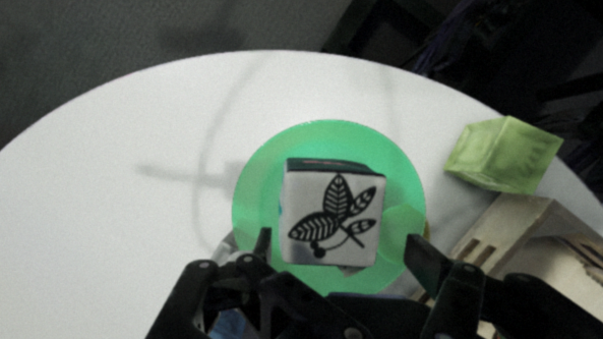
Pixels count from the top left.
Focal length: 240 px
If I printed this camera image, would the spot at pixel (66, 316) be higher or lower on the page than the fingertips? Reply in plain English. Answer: The spot at pixel (66, 316) is lower in the camera image.
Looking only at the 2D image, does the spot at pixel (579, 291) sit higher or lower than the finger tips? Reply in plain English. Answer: The spot at pixel (579, 291) is lower in the 2D image.
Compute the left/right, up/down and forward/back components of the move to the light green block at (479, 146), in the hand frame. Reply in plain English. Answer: The hand-frame displacement from the fingertips to the light green block at (479, 146) is 146 mm to the right, 55 mm up and 80 mm forward.
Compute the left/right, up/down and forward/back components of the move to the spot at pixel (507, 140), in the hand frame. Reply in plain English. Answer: The hand-frame displacement from the fingertips to the spot at pixel (507, 140) is 159 mm to the right, 60 mm up and 66 mm forward.
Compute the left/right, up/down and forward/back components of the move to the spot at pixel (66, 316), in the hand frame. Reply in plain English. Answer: The hand-frame displacement from the fingertips to the spot at pixel (66, 316) is 311 mm to the left, 156 mm down and 84 mm forward.
